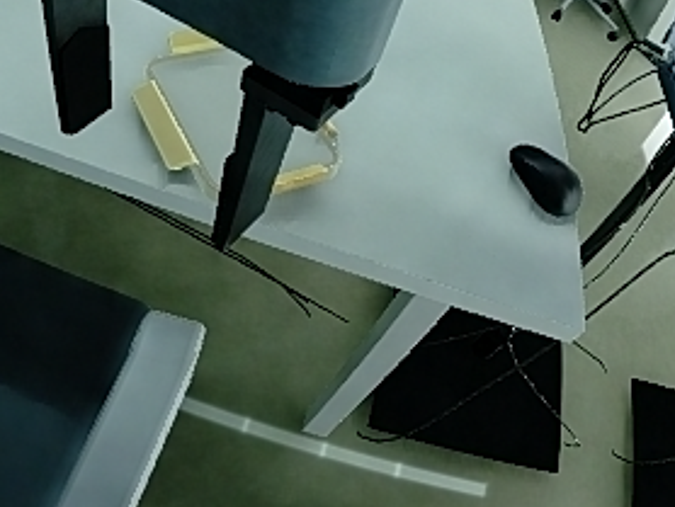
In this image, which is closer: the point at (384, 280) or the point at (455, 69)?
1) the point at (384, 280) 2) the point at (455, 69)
1
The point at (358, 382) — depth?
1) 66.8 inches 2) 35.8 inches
2
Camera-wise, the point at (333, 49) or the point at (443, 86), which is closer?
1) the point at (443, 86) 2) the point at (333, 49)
2
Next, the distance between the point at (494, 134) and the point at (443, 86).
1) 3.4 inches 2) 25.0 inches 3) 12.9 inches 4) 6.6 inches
1
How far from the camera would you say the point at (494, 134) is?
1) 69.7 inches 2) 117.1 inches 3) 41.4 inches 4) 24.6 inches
4
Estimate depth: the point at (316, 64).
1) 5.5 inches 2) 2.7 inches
1
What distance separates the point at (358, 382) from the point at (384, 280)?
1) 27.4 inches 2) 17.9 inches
2
